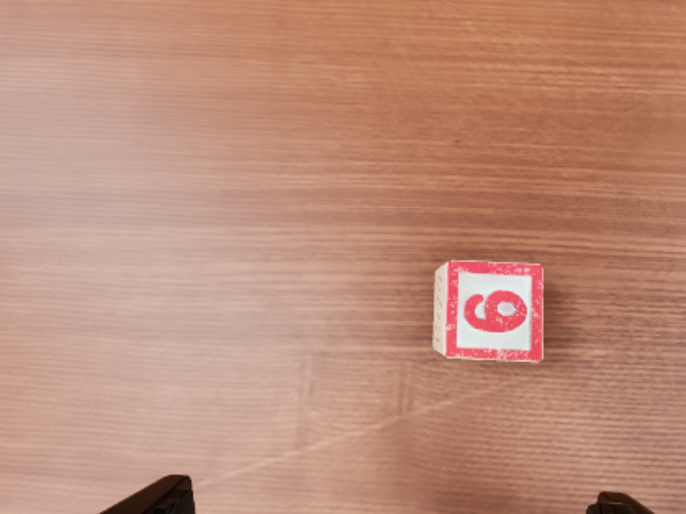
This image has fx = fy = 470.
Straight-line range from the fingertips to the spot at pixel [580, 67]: 6.8 inches.
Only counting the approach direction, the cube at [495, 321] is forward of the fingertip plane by 2.5 inches.
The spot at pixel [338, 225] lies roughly 4.3 inches from the fingertips.
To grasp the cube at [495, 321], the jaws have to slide right.
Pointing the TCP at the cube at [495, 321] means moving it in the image up.
